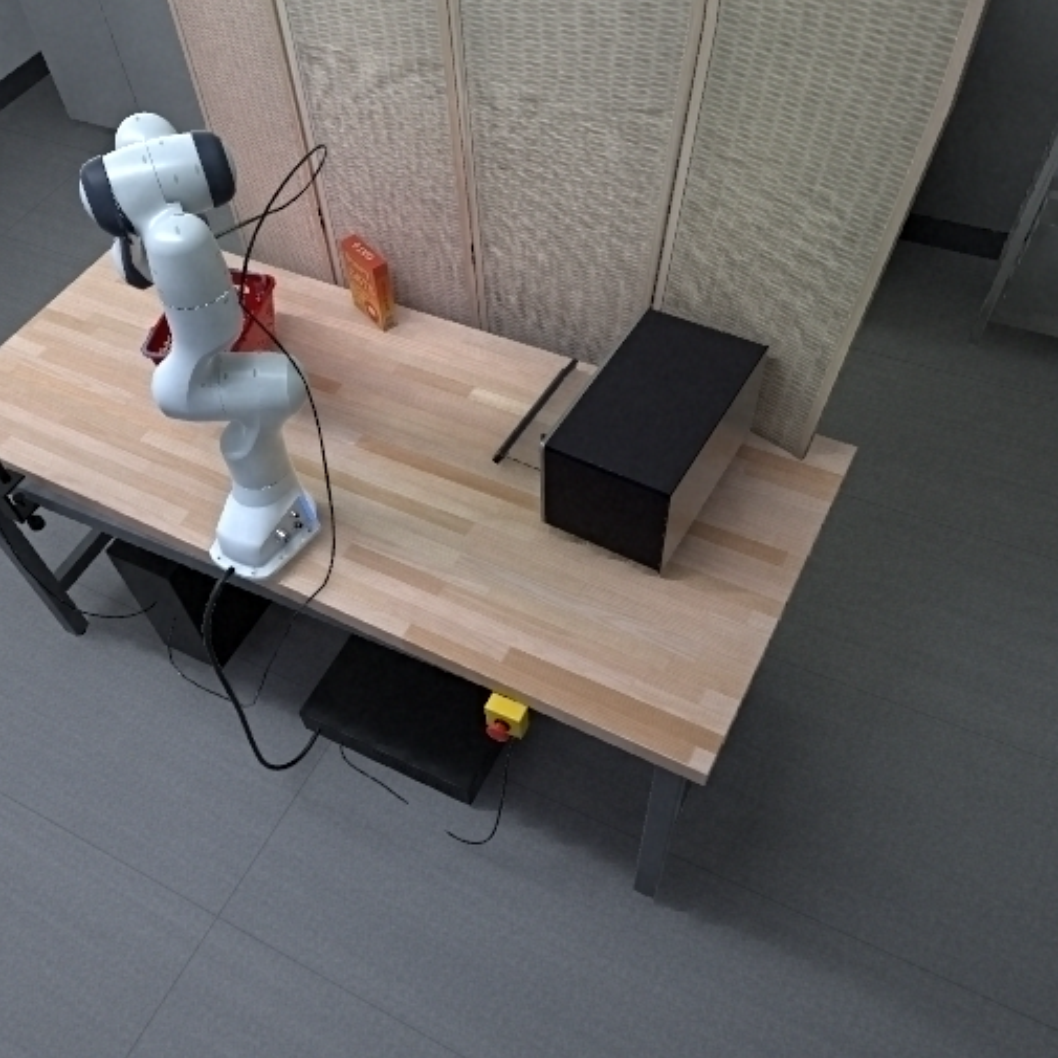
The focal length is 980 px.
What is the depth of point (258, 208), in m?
2.339
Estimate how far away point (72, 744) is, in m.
2.556
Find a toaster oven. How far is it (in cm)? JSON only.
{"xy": [650, 432], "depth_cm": 162.5}
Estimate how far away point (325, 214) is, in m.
2.137
